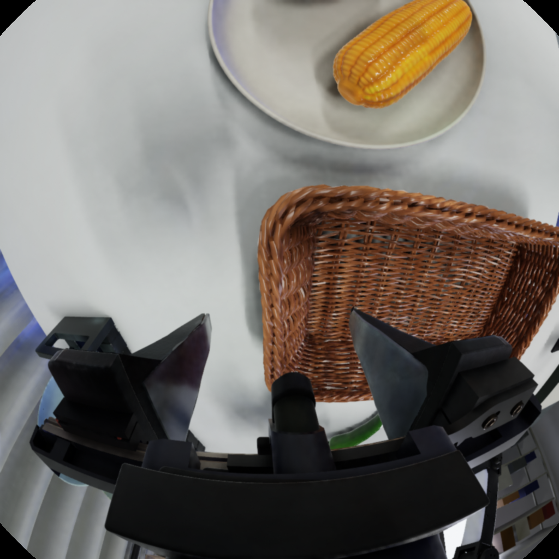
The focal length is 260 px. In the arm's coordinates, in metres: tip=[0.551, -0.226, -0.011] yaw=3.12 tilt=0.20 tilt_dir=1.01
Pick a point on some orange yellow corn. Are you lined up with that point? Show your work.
Orange yellow corn: at (414, 44)
Going straight down, the gripper lands at: (284, 286)
Offset right in the image ≈ 0.071 m
Offset up in the image ≈ 0.155 m
Image right, in the arm's axes = (cos(yaw), sin(yaw)) = (cos(3.12), sin(3.12)) = (-1.000, 0.022)
Image up, in the arm's axes = (-sin(yaw), cos(yaw)) = (-0.022, -1.000)
Move = offset right * image right + offset up * image up = 0.071 * (-1.000, 0.022) + 0.155 * (-0.022, -1.000) = (-0.074, -0.153) m
New position = tip + move = (0.551, -0.226) + (-0.074, -0.153) = (0.477, -0.379) m
Length of the move = sqrt((-0.074)^2 + (-0.153)^2) = 0.170 m
Lined up (within 0.02 m)? 0.170 >= 0.02, so no
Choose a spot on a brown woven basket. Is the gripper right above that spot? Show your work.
Brown woven basket: at (290, 338)
Going straight down, the gripper lands at: (284, 286)
Offset right in the image ≈ 0.005 m
Offset up in the image ≈ -0.057 m
Image right, in the arm's axes = (cos(yaw), sin(yaw)) = (cos(3.12), sin(3.12)) = (-1.000, 0.022)
Image up, in the arm's axes = (-sin(yaw), cos(yaw)) = (-0.022, -1.000)
Move = offset right * image right + offset up * image up = 0.005 * (-1.000, 0.022) + (-0.057) * (-0.022, -1.000) = (-0.004, 0.057) m
New position = tip + move = (0.551, -0.226) + (-0.004, 0.057) = (0.547, -0.169) m
Length of the move = sqrt((-0.004)^2 + 0.057^2) = 0.057 m
Lined up (within 0.02 m)? 0.057 >= 0.02, so no
